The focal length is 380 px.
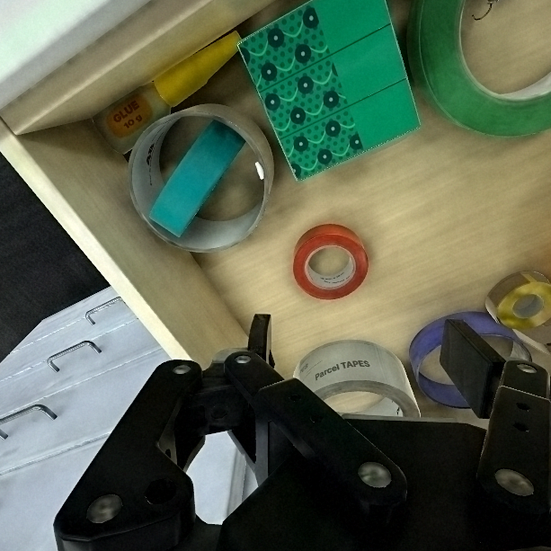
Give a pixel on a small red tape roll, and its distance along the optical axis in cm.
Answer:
(305, 276), 27.2 cm

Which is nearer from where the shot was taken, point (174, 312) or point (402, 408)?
point (174, 312)

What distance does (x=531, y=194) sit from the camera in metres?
0.255

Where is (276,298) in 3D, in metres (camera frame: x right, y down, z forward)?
(0.001, 0.019, 0.306)

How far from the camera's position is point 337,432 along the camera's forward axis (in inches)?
3.18

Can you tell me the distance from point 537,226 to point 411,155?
10.7 centimetres

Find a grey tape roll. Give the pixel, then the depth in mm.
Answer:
(142, 174), 229 mm

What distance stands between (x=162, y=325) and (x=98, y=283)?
1.060 meters

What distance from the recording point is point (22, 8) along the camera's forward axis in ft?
0.425

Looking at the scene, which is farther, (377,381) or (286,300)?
(286,300)

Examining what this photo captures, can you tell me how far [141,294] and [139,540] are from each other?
16.1 cm

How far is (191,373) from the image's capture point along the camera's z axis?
111 mm

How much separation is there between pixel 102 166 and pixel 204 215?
0.240 feet

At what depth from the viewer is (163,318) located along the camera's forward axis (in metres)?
0.224

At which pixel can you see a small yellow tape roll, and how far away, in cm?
[527,288], 27.4 cm

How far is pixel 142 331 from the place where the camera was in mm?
653

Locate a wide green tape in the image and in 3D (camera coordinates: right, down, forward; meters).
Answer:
(435, 25), at (0.081, -0.127, 0.191)

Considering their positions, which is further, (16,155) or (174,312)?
(174,312)

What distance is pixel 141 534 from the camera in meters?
0.066

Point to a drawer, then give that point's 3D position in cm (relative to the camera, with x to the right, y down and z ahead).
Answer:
[40,332], at (-61.6, 14.9, 99.0)

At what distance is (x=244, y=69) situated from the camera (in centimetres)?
22.8

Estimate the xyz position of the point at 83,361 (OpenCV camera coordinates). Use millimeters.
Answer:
(-343, 154, 673)
